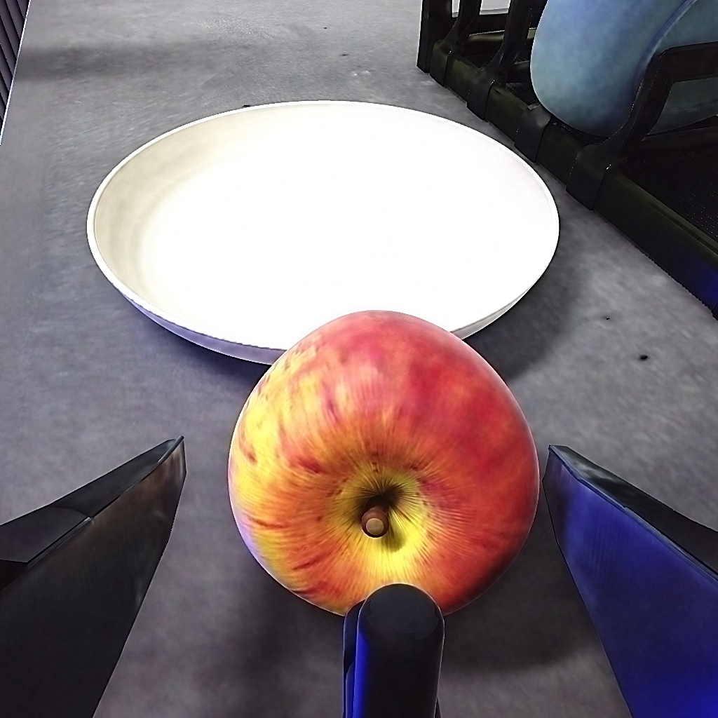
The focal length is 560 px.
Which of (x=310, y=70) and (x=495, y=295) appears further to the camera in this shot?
(x=310, y=70)

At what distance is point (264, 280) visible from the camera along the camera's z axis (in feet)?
0.78

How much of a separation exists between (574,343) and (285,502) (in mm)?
155

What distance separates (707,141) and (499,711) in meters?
0.31

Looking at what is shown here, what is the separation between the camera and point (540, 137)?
0.32 meters

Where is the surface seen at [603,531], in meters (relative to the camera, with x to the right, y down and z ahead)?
(0.048, 0.034, 0.109)

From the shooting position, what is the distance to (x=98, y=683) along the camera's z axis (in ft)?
0.32

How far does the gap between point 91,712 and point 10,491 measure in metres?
0.10

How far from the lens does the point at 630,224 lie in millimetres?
269

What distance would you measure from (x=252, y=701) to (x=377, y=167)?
26.0 cm

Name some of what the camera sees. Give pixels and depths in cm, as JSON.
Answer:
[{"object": "white plate", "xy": [203, 227], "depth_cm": 26.5}]

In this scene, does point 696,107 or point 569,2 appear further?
point 696,107

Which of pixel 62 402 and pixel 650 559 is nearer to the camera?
pixel 650 559

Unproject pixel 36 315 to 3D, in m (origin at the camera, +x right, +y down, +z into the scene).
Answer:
(-0.131, -0.018, 0.228)

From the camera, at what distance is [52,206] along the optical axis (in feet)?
0.94

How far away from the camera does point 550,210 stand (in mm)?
238

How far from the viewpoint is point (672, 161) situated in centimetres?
31.2

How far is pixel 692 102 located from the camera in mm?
287
